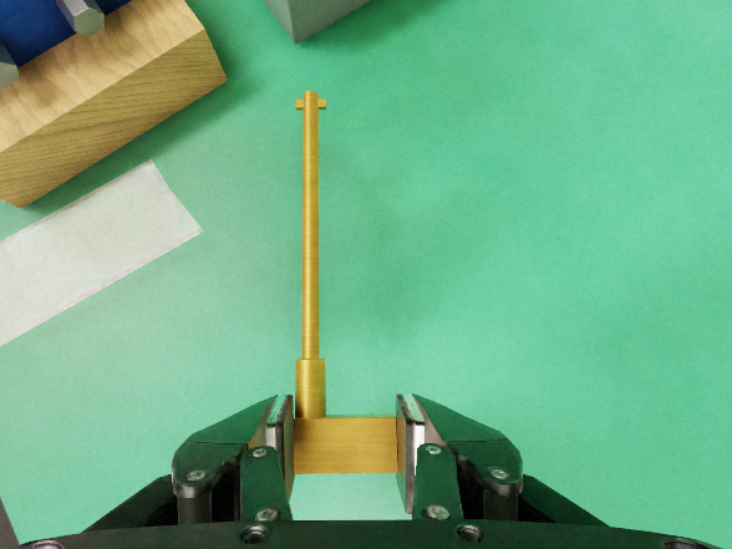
Tool tip moves 6 centimetres along its heading. Still short of the plate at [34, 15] afterwards?
Answer: Nope.
Estimate the sideways and vertical offset of the rod at [92, 18] from the gripper's line of sight.
Answer: 10.1 centimetres left and 15.4 centimetres up, roughly.
how much do we translate the arm in the plane perpendicular to the gripper's axis to target the plate
Answer: 12.6 centimetres left and 15.6 centimetres up to line up with the plate.
